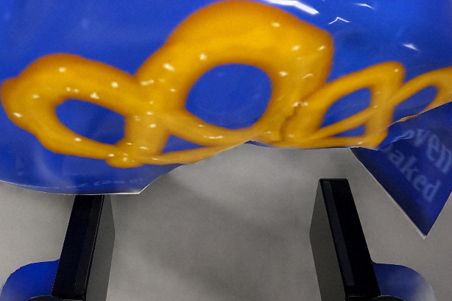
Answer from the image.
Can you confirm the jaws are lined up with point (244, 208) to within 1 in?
yep
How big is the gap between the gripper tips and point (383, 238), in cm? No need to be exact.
6
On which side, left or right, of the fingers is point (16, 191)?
left
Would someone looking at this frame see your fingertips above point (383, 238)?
yep
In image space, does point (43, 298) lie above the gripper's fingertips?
nope
